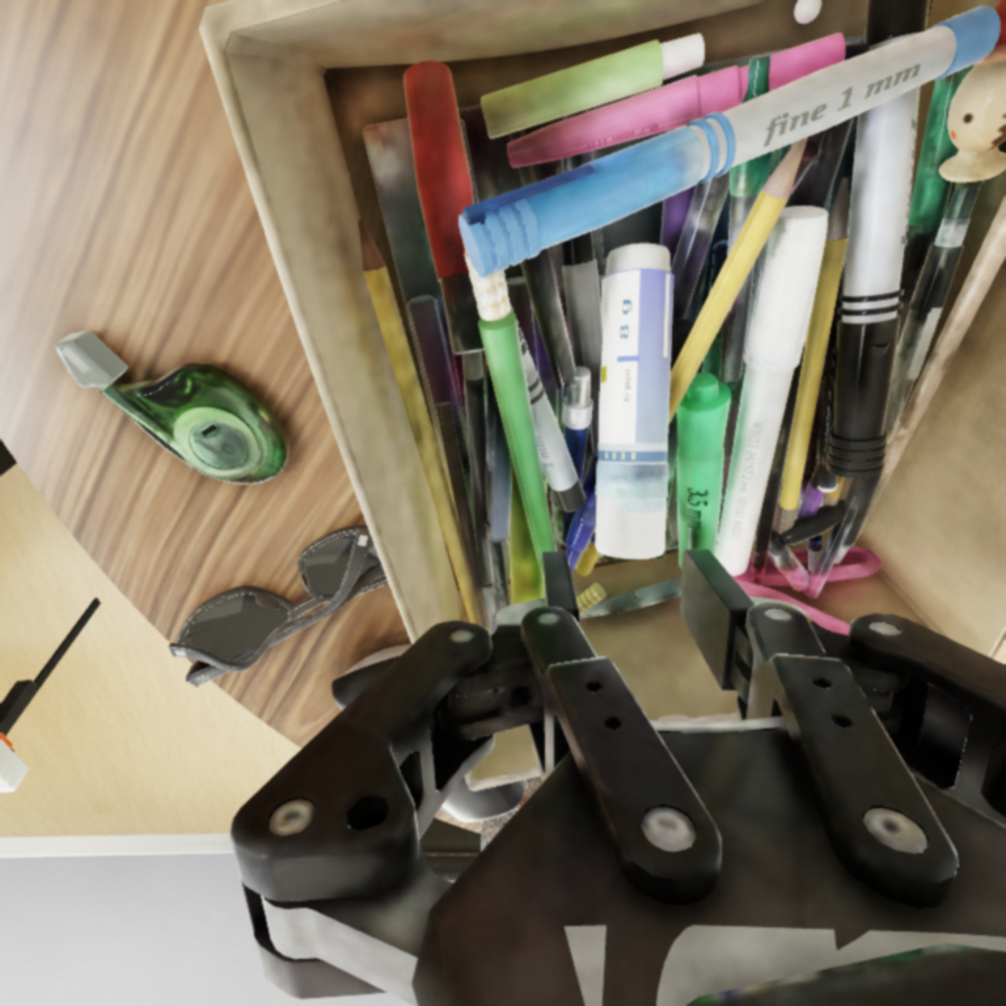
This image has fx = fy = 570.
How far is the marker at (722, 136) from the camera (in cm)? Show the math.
Actual size ≈ 13.1 cm
Endpoints: (465, 246), (999, 20)
Size in the image = √((999 − 465)² + (246 − 20)²) = 580 px
Depth = focal length × actual size / size in the image = 570 × 13.1 / 580 = 12.9 cm
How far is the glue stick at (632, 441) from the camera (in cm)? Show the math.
Actual size ≈ 9.7 cm
Endpoints: (629, 559), (638, 243)
Size in the image = √((638 − 629)² + (559 − 243)²) = 316 px
Depth = focal length × actual size / size in the image = 570 × 9.7 / 316 = 17.5 cm
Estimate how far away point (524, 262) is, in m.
0.170
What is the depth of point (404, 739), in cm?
9.3
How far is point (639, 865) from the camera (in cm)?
6.3
